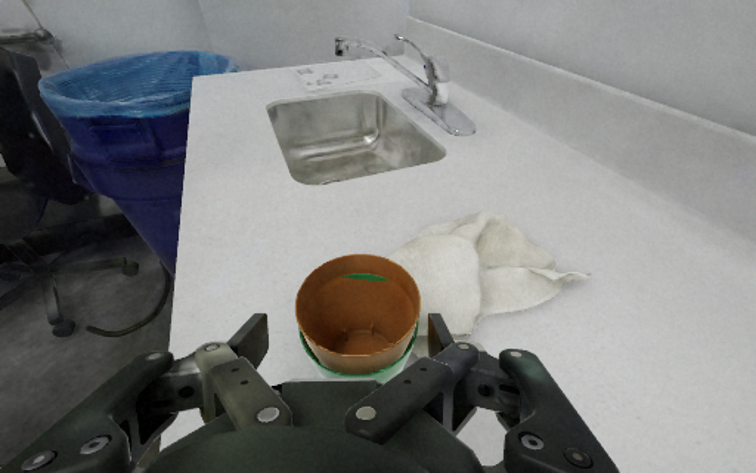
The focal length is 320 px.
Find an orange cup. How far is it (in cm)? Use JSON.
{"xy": [340, 342], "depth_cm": 26.0}
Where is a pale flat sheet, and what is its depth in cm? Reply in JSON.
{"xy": [327, 77], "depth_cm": 84.2}
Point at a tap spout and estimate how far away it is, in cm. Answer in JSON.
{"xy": [439, 92], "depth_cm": 63.2}
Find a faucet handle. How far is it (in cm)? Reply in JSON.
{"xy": [436, 70], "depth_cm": 60.0}
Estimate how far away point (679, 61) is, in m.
0.405
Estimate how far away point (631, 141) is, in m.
0.468
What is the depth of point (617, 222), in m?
0.407
